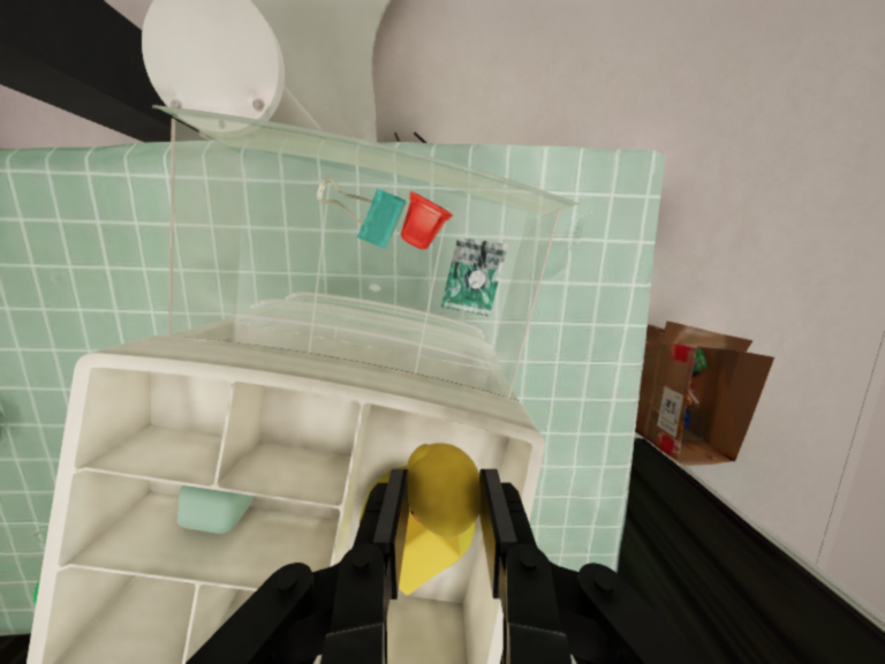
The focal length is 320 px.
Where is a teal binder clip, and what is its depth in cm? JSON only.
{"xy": [372, 233], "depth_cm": 20.6}
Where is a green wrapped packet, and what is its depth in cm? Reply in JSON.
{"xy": [478, 281], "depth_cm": 21.4}
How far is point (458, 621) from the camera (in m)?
0.198
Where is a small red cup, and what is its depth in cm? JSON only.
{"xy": [422, 220], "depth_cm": 19.0}
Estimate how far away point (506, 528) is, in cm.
10.0
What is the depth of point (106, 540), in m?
0.154
